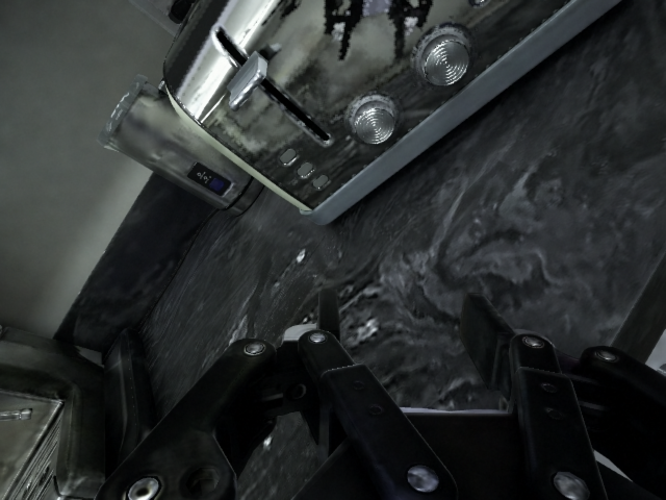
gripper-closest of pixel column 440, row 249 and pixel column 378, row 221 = pixel column 440, row 249
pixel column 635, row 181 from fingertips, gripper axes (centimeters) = right: 11.1 / up: 5.0 / forward: 2.8
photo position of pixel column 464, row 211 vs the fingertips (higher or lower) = higher
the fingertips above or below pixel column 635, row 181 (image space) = below
